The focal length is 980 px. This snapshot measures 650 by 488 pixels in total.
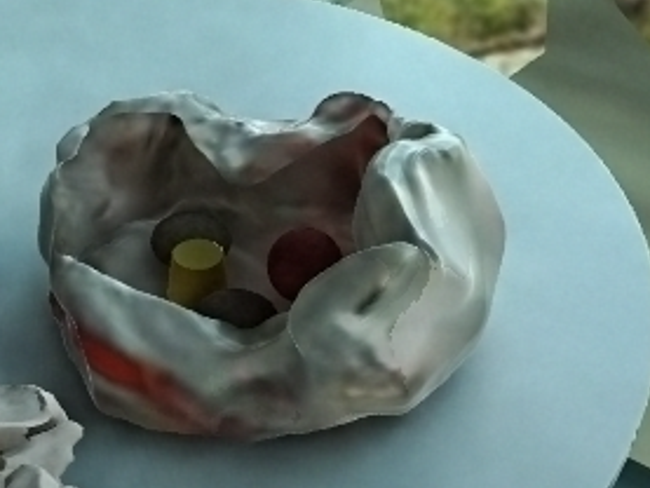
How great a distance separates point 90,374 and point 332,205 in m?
0.29

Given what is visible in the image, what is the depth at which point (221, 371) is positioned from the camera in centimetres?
61.3

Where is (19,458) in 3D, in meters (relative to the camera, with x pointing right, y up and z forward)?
(-0.166, -0.116, 0.523)

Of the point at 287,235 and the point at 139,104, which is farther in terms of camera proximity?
the point at 139,104

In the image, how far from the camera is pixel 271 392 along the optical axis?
61.9 centimetres

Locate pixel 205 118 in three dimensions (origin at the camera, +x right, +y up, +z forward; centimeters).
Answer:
(-9.7, 10.2, 78.4)

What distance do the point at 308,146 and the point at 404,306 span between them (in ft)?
0.72

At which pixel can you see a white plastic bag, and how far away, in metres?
(395, 275), 0.544 metres

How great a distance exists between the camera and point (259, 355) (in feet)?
2.00

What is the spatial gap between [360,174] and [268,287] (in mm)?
134

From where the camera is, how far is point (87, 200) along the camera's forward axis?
29.90 inches

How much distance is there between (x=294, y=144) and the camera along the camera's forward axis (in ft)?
2.47

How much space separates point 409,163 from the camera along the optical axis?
592 mm

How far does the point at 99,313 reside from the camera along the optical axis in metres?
0.62

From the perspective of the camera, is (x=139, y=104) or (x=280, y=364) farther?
(x=139, y=104)

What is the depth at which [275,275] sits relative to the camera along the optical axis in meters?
0.67

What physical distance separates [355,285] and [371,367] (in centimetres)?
7.1
